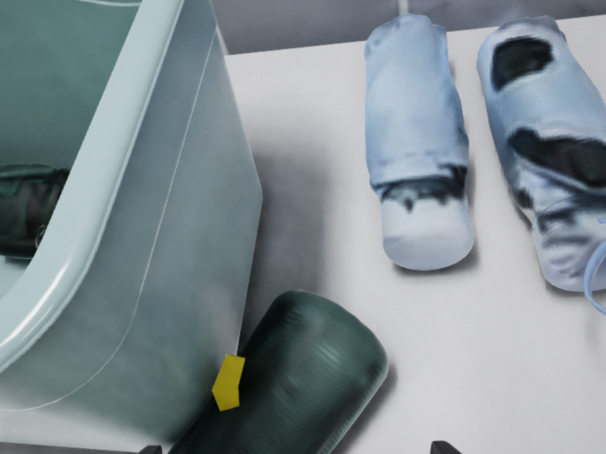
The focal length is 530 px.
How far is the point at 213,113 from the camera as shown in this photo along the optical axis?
23.5cm

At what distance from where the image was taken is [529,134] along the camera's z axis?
10.74 inches

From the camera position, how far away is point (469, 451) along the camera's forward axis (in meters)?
0.24

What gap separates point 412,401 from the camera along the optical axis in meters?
0.26

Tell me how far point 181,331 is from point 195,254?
0.03 meters

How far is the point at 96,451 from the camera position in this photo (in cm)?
27.2

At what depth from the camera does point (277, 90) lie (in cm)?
39.4

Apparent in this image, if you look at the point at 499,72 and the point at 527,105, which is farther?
the point at 499,72

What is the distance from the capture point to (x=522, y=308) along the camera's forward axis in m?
0.27

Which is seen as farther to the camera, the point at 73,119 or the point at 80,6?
the point at 73,119

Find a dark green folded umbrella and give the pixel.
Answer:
(289, 390)

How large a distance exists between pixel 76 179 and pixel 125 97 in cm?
2.8

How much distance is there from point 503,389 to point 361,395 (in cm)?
7.2

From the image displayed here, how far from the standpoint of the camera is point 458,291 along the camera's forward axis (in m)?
0.28

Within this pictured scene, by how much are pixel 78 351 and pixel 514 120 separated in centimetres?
24.3

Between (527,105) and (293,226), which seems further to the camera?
(293,226)

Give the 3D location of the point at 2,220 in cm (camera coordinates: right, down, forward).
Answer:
(-18.2, -0.4, 32.0)

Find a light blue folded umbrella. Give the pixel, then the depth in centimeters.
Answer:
[396,89], 30.1 centimeters

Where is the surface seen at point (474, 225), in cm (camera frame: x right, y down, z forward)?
(9.8, -0.1, 30.0)
